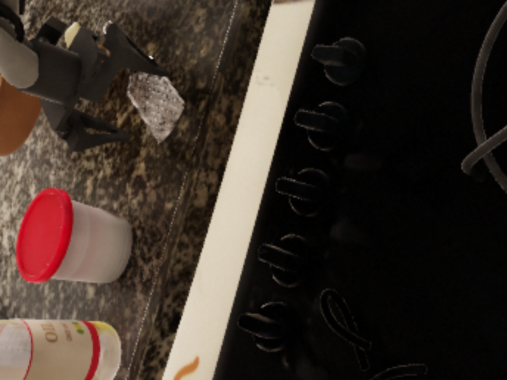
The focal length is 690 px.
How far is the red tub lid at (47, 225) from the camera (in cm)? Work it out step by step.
Actual size ≈ 10.8 cm
Opposite edges: (31, 282), (58, 188)
Size in pixels = √((58 − 31)² + (282 − 188)²) = 98 px
Distance = focal length × actual size ÷ size in pixels = 690 × 10.8 ÷ 98 = 76.0 cm
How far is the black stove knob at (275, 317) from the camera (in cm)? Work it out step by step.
Actual size ≈ 3.9 cm
Opposite edges: (254, 340), (288, 305)
Size in pixels = √((288 − 254)² + (340 − 305)²) = 49 px
Distance = focal length × actual size ÷ size in pixels = 690 × 3.9 ÷ 49 = 54.9 cm
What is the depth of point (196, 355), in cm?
62.2
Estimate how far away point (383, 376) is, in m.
0.46
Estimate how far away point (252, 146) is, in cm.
63.2
